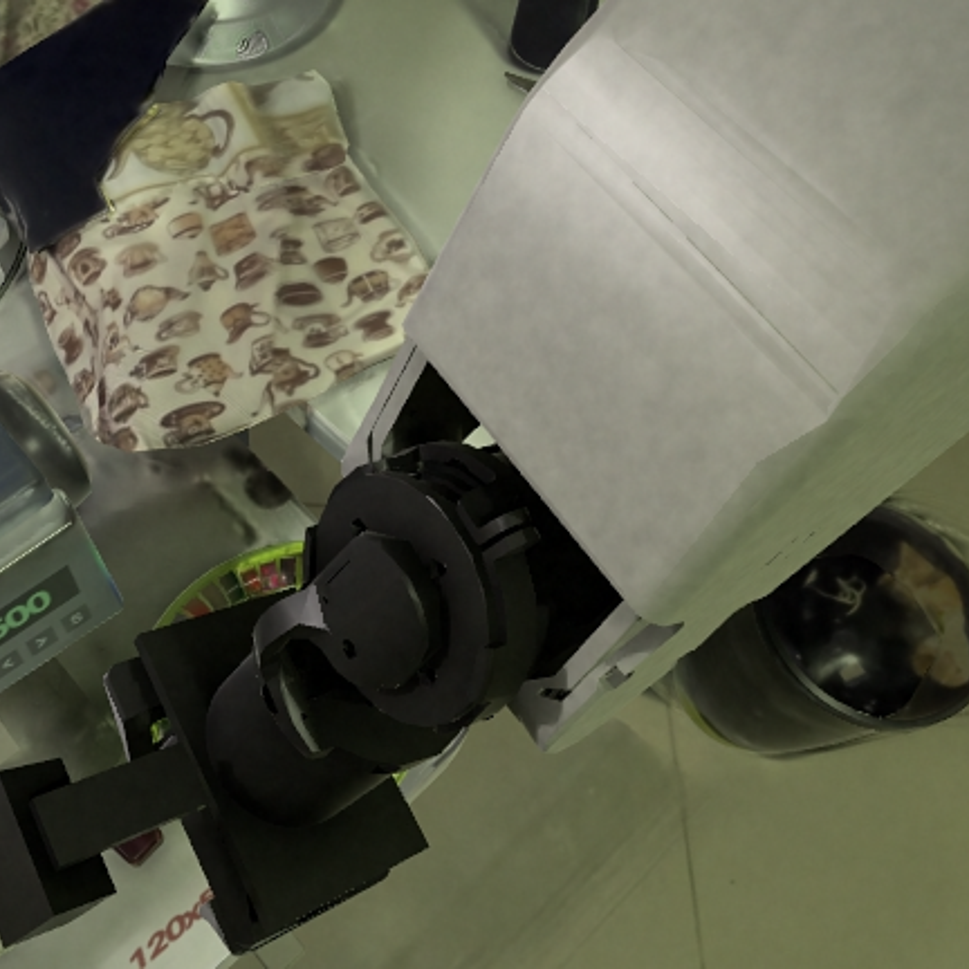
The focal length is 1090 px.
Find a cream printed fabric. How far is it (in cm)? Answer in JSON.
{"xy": [272, 140], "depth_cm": 66.3}
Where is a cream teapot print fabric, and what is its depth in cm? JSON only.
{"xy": [153, 339], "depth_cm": 60.1}
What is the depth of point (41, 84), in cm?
65.8
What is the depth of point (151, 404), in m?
0.590
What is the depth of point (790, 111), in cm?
17.7
